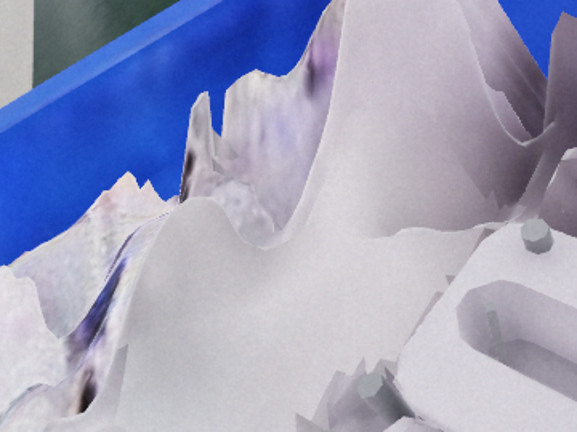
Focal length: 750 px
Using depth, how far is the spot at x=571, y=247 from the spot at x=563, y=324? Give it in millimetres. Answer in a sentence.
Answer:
The vector from the spot at x=571, y=247 to the spot at x=563, y=324 has a length of 10 mm.
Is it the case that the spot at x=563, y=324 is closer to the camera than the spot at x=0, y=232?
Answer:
yes
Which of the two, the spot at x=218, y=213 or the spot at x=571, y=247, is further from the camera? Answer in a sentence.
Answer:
Checking the spot at x=218, y=213 against the spot at x=571, y=247, the farther from the camera turns out to be the spot at x=218, y=213.
